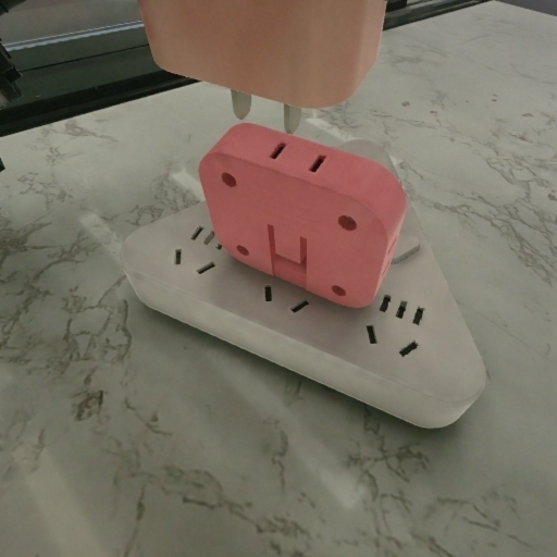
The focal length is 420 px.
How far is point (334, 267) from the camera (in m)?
0.139
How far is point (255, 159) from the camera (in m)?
0.121
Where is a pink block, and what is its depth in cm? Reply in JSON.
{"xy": [331, 205], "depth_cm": 11.7}
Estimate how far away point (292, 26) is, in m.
0.062
